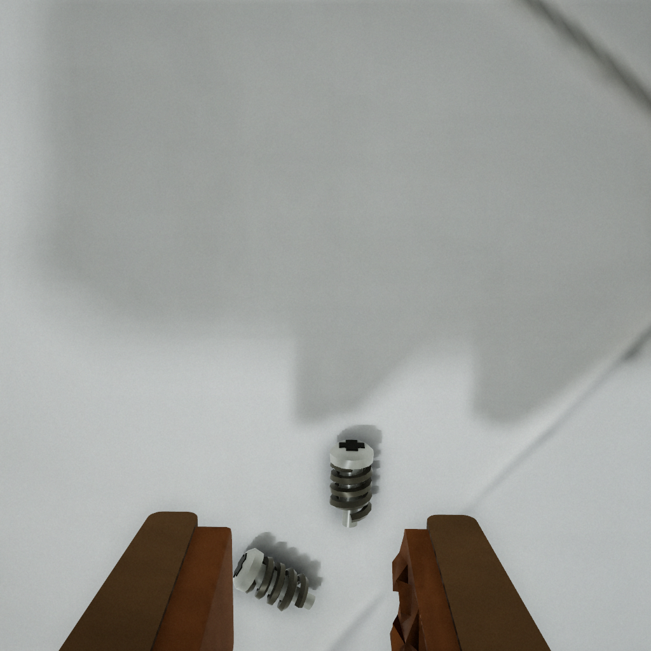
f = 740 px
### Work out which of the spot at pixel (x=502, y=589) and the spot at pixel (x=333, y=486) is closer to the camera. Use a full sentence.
For the spot at pixel (x=502, y=589) versus the spot at pixel (x=333, y=486), closer to the camera is the spot at pixel (x=502, y=589).

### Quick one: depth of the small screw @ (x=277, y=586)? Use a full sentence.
The small screw @ (x=277, y=586) lies at roughly 3.7 inches from the camera.

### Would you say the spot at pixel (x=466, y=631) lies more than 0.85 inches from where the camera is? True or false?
True.

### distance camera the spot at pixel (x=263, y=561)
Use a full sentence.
The spot at pixel (x=263, y=561) has a depth from the camera of 3.8 inches.

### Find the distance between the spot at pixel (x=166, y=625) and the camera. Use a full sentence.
The spot at pixel (x=166, y=625) appears at a camera distance of 2.0 inches.

